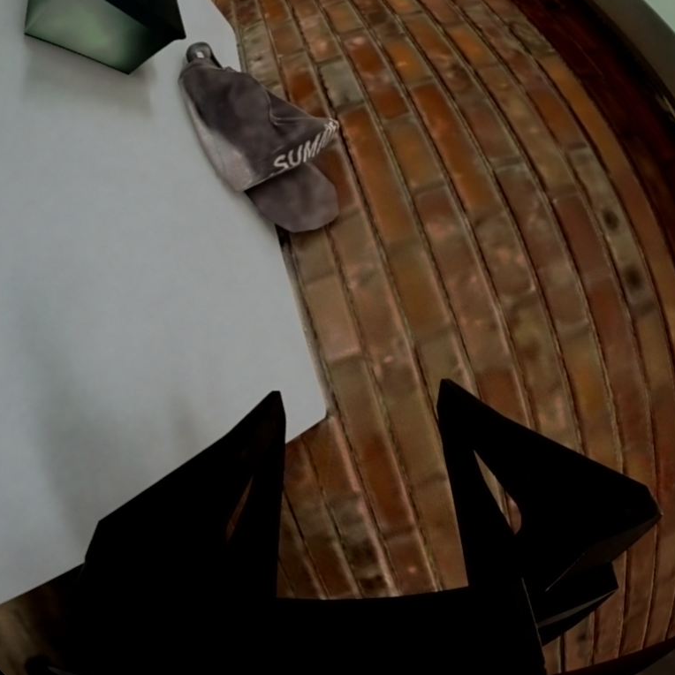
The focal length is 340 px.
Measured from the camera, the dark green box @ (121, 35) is 0.15 m away.
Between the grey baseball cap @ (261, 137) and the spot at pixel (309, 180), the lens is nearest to the grey baseball cap @ (261, 137).
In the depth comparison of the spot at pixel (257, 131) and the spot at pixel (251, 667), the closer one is the spot at pixel (251, 667).
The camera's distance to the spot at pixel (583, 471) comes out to 0.05 m.
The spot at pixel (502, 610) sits 0.03 m from the camera.
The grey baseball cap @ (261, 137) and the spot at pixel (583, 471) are 0.37 m apart.
